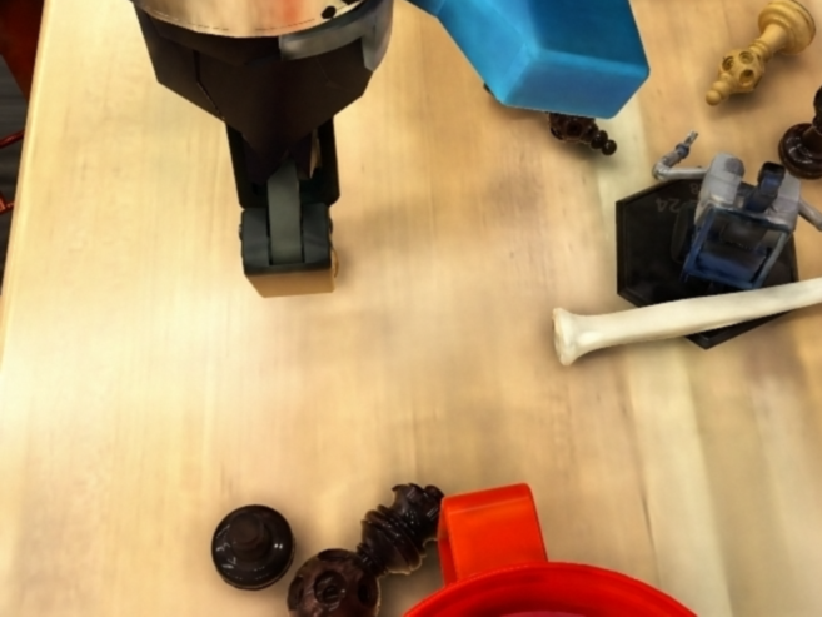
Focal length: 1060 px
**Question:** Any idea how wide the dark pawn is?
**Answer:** Roughly 3.0cm

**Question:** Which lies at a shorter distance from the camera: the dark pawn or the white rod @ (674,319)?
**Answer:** The dark pawn

